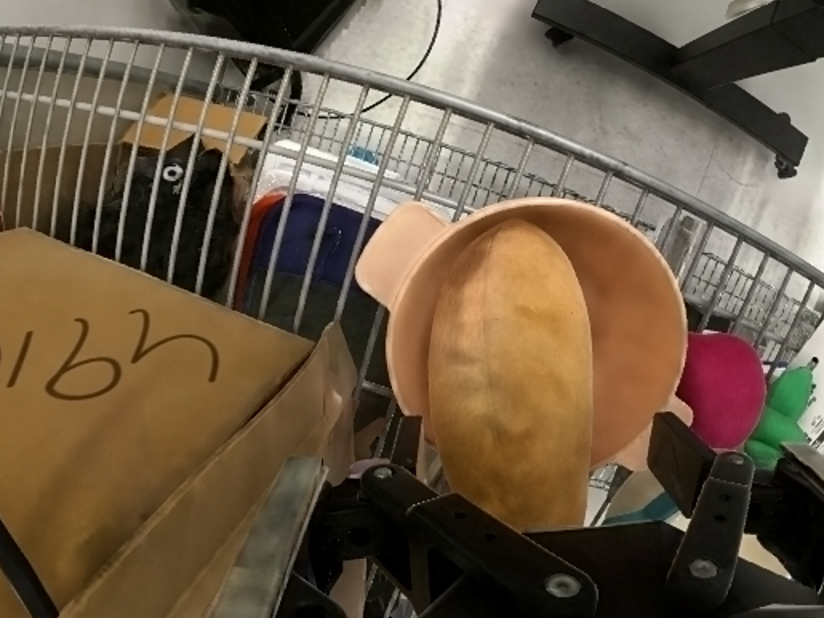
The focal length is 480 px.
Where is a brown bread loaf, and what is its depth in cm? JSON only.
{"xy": [504, 362], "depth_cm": 16.2}
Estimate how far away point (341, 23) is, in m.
0.785
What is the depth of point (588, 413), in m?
0.169
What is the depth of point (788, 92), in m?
0.818
